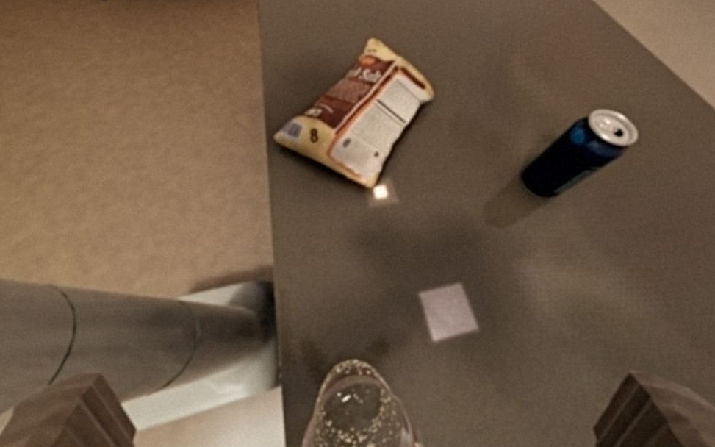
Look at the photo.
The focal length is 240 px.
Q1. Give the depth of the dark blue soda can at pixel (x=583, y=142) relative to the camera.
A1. Estimated at 28.0 centimetres.

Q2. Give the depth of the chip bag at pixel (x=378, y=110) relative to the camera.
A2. Estimated at 37.0 centimetres.

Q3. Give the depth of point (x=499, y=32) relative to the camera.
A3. Estimated at 57.3 centimetres.

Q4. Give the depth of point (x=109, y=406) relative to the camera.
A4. Estimated at 6.8 centimetres.

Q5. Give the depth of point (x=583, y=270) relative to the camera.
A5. Estimated at 32.6 centimetres.

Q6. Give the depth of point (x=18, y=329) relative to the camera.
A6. Estimated at 20.5 centimetres.

